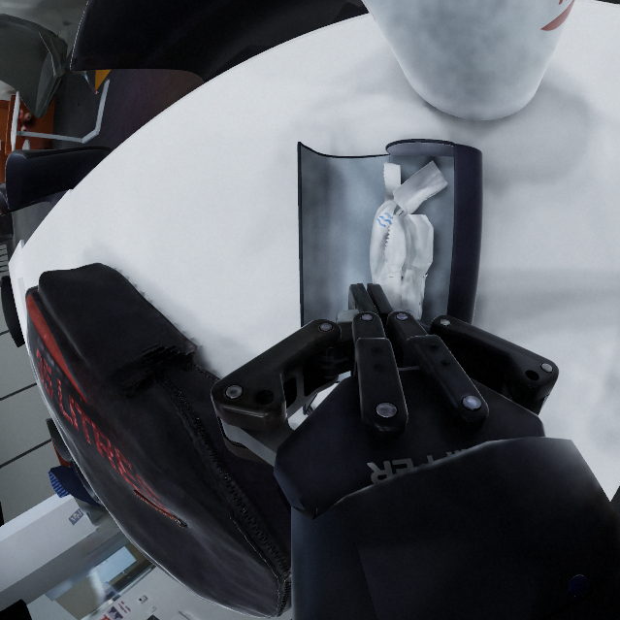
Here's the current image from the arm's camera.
Which has the larger distance to the camera, the crumpled cloth at pixel (401, 233) or the surface at (177, 544)?
the surface at (177, 544)

Which has the larger distance to the camera, the surface at (343, 294) or the surface at (524, 256)?
the surface at (343, 294)

Which has the larger distance to the camera, the surface at (155, 442) or the surface at (537, 143)?
the surface at (155, 442)

Which has the larger distance to the camera, the surface at (165, 453) or the surface at (233, 272)?
the surface at (233, 272)

what is distance between the surface at (524, 256) and the crumpled cloth at pixel (401, 233)
A rough figure will do.
0.08 m

Please determine how far apart the surface at (537, 143) and the surface at (155, 442) are. A rough figure will do.
0.32 m

